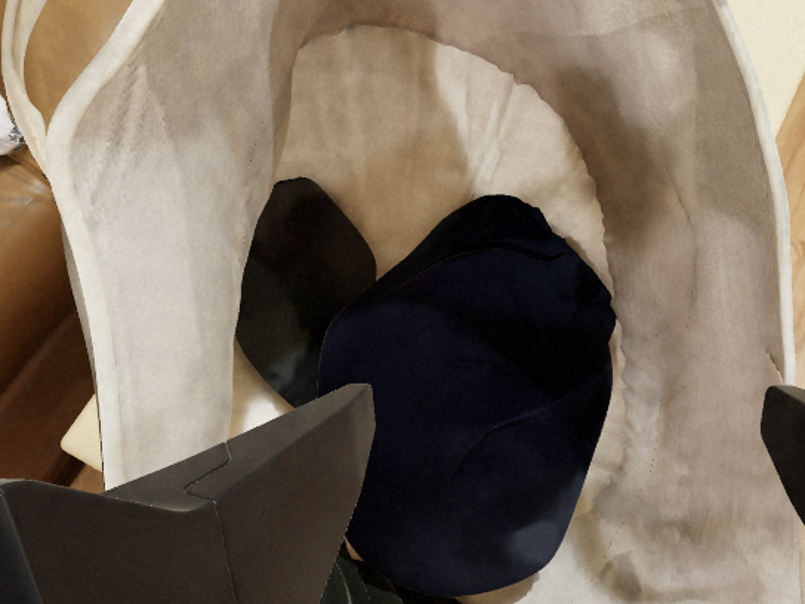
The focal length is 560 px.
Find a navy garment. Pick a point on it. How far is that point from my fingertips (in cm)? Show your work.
Where the fingertips would meet: at (563, 411), depth: about 11.0 cm
Navy garment: at (530, 313), depth: about 43.1 cm
Ahead = object depth - fingertip depth = 43.1 - 11.0 = 32.1 cm
Right of the fingertips: about 3.4 cm
Down from the fingertips: about -2.5 cm
Distance = sqrt(ahead^2 + right^2 + down^2) = sqrt(32.1^2 + 3.4^2 + (-2.5)^2) = 32.4 cm
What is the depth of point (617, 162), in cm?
40.0
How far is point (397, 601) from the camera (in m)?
0.394
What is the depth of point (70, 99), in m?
0.176
